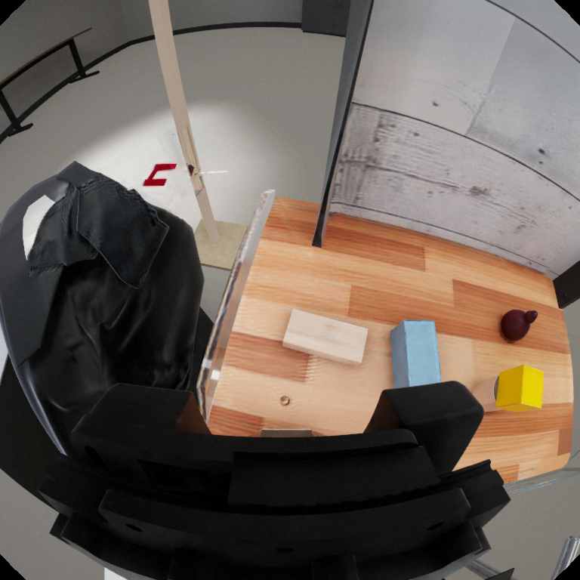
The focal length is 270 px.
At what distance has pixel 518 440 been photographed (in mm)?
164

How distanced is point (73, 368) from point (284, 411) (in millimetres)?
203

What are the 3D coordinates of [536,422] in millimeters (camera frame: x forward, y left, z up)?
(169, -251, -135)

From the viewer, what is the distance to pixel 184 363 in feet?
1.421

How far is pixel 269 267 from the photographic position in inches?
9.25

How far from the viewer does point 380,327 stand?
0.701 ft

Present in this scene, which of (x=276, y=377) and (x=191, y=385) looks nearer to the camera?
(x=276, y=377)

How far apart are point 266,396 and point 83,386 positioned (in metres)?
0.172

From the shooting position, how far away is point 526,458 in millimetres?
154

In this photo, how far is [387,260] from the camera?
0.795ft

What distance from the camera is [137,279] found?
0.716ft

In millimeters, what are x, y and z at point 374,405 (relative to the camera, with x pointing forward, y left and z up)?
(186, -64, -88)

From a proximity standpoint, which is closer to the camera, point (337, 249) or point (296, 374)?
point (296, 374)

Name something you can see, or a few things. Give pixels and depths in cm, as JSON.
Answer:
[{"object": "yellow block", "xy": [514, 393], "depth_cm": 13.8}, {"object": "dark red wooden bulb", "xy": [516, 328], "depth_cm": 19.2}, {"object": "long flat wooden block", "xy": [343, 334], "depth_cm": 19.5}]

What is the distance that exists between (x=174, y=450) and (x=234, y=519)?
1.4cm

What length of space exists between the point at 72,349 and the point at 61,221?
17.7 centimetres

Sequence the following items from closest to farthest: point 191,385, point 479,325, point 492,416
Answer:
point 492,416
point 479,325
point 191,385

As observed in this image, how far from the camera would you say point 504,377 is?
15.8 centimetres
